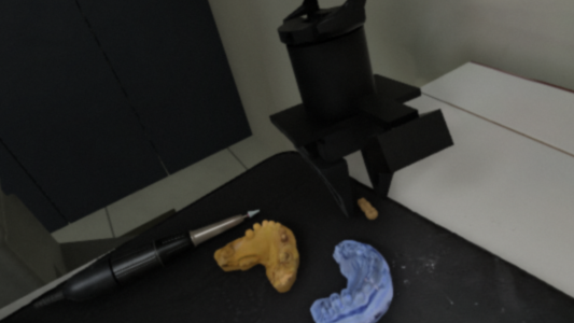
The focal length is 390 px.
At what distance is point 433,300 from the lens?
26.5 cm

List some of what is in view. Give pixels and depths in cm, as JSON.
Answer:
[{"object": "black rotary handpiece", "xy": [101, 278], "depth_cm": 32.5}, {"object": "yellow dental cast", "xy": [283, 260], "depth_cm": 30.2}, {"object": "blue dental cast", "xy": [343, 308], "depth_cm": 25.4}]

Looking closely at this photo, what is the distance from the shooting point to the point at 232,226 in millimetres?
360

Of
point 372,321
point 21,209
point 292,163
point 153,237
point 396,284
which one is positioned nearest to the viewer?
point 372,321

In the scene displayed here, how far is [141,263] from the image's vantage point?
0.333 m

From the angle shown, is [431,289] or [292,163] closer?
[431,289]

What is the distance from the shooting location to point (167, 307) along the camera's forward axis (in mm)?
315

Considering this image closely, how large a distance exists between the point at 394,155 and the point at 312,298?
141 millimetres

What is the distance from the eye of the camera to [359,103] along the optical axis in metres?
0.248

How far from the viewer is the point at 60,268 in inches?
29.69

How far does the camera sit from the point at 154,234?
0.389 m

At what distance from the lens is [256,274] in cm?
32.1

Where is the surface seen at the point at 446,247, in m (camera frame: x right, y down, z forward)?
(0.127, 0.068, 0.298)

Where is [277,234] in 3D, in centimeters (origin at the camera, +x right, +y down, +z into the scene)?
(-0.7, 6.1, 32.4)

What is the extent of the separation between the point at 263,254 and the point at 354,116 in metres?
0.142

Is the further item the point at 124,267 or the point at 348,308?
the point at 124,267

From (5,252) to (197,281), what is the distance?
25.5 cm

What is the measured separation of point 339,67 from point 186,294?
21.7 centimetres
